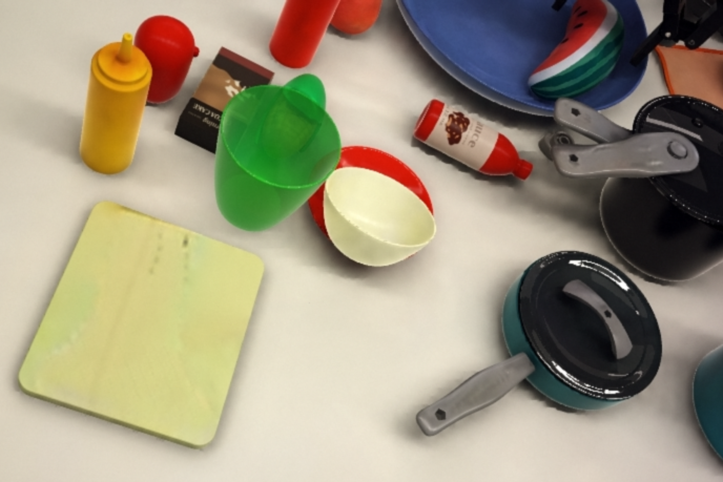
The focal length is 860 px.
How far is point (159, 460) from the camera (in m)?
0.487
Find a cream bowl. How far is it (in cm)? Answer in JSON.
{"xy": [374, 203], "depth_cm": 60.4}
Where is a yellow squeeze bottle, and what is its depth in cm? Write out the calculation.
Position in the image: (106, 102)
Edge pixels: (86, 99), (144, 107)
Apparent span = √((144 - 86)² + (107 - 99)²) = 59 px
Actual span ≈ 3.4 cm
Distance from the camera = focal length × actual span / apparent span = 860 × 3.4 / 59 = 49.6 cm
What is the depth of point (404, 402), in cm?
55.6
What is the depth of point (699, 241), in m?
0.619
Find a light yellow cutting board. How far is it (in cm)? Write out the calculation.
Position in the image: (105, 332)
Edge pixels: (53, 293), (238, 354)
Apparent span = √((238 - 53)² + (354 - 293)²) = 195 px
Actual span ≈ 11.5 cm
Distance from the camera = focal length × actual span / apparent span = 860 × 11.5 / 195 = 50.7 cm
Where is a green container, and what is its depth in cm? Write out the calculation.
Position in the image: (279, 174)
Edge pixels: (216, 202), (316, 102)
Apparent span = √((316 - 216)² + (202 - 102)²) = 141 px
Actual span ≈ 9.1 cm
Distance from the camera = focal length × actual span / apparent span = 860 × 9.1 / 141 = 55.5 cm
